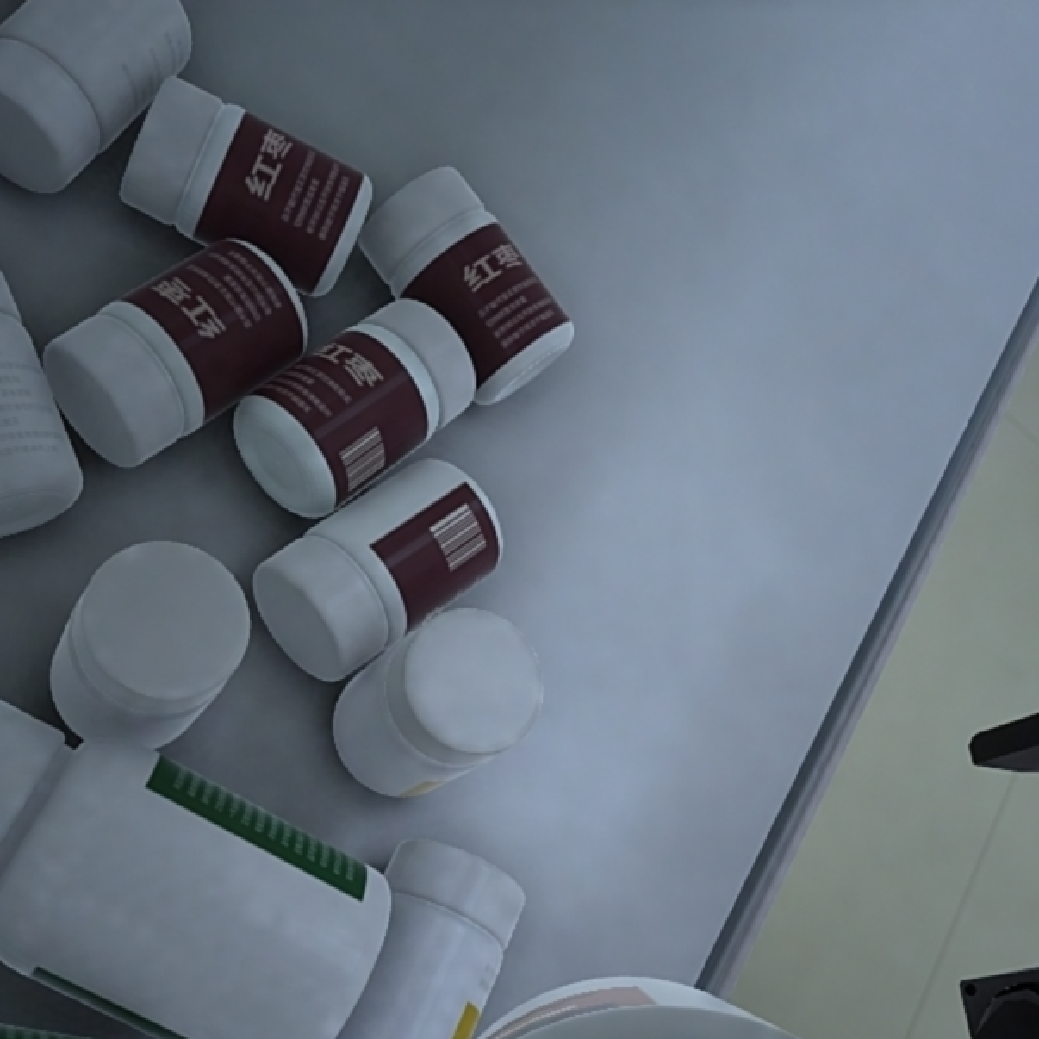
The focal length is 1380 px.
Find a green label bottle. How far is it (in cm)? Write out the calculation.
Pixel: (236, 988)
Endpoints: (15, 823), (354, 1005)
Apparent size = √((354 − 15)² + (1005 − 823)²) = 385 px
True size ≈ 7.2 cm
Distance from the camera = focal length × true size ÷ apparent size = 1380 × 7.2 ÷ 385 = 25.8 cm
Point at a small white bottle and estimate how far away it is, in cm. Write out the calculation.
Pixel: (379, 746)
Endpoints: (358, 674), (435, 789)
Apparent size = √((435 − 358)² + (789 − 674)²) = 138 px
True size ≈ 3.2 cm
Distance from the camera = focal length × true size ÷ apparent size = 1380 × 3.2 ÷ 138 = 32.0 cm
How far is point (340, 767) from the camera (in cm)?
32.9
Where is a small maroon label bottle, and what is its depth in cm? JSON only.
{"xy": [217, 348], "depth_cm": 30.8}
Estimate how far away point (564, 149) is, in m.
0.407
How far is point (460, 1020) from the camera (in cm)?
29.4
